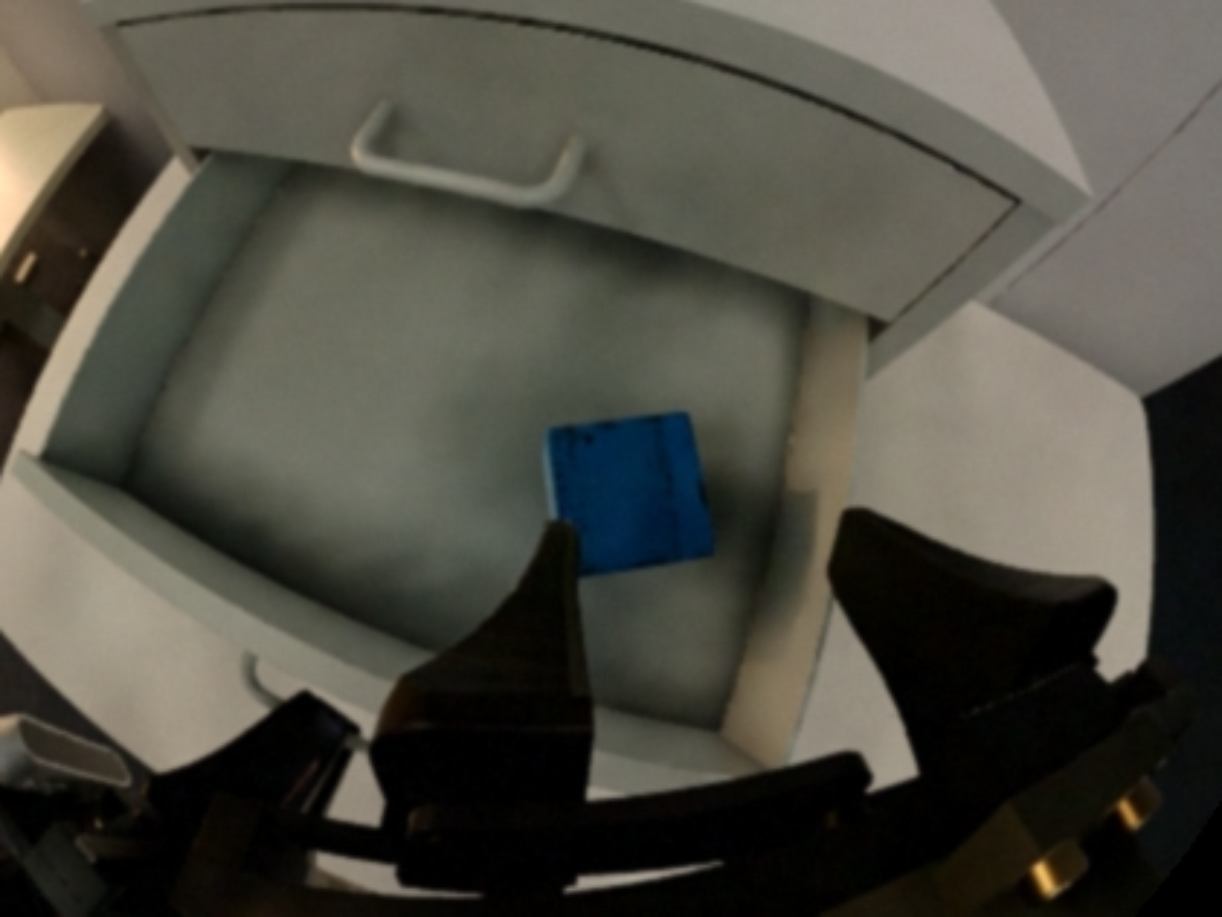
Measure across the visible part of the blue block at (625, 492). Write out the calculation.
True size ≈ 5.1 cm
Opposite edges: (549, 506), (702, 480)
Size in pixels = √((702 - 549)² + (506 - 480)²) = 155 px
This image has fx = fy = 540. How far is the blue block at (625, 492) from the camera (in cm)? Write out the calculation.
Distance = focal length · true size / size in pixels = 540 · 5.1 / 155 = 17.8 cm
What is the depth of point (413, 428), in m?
0.23
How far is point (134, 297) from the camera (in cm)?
19.1
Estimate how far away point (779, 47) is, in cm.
9.9
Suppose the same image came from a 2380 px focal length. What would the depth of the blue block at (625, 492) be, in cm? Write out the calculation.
Distance = focal length · true size / size in pixels = 2380 · 5.1 / 155 = 78.3 cm
